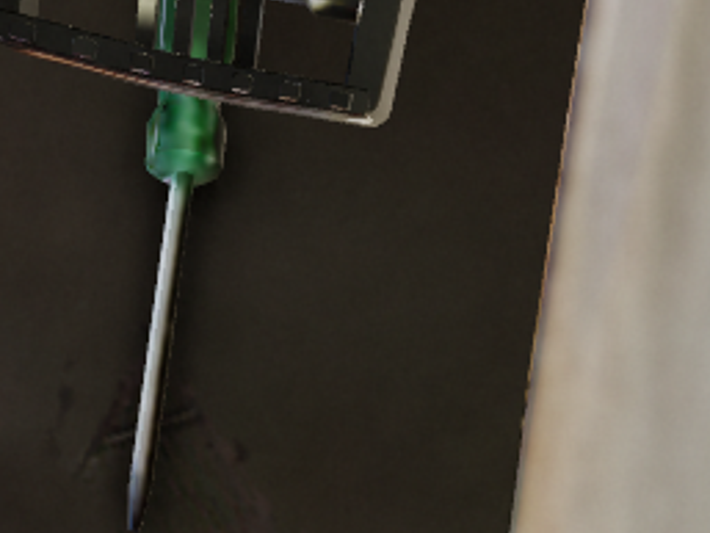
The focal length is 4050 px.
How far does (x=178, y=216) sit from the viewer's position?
1.051m

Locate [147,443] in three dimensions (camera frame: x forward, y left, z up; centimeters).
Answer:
(102.7, 5.3, -4.5)

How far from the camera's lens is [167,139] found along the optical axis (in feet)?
3.457

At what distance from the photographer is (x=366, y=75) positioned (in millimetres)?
795

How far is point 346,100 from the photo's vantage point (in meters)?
0.791

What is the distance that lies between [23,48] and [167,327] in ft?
0.827

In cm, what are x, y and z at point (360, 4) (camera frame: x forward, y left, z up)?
(79.7, -0.1, 5.2)

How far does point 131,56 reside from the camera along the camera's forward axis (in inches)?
31.10

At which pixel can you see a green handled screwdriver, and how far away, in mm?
(186, 139), 1053 mm

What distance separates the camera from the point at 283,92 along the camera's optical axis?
79.0 cm

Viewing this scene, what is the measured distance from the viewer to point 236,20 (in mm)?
1080

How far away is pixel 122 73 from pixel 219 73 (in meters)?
0.019

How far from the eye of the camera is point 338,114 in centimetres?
79.7
